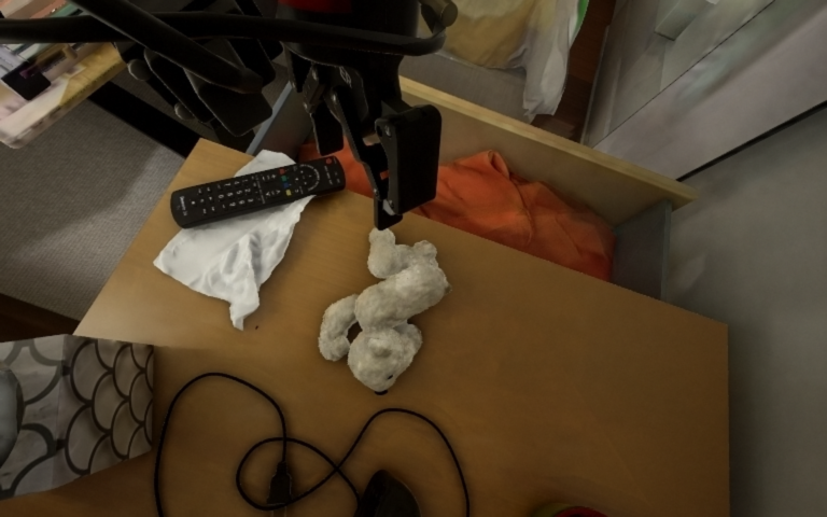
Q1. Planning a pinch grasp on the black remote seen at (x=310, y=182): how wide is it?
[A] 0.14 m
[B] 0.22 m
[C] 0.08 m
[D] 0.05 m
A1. [D]

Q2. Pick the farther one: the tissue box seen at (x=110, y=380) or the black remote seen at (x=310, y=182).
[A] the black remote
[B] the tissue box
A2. [A]

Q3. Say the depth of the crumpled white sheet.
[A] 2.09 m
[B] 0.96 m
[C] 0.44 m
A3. [C]

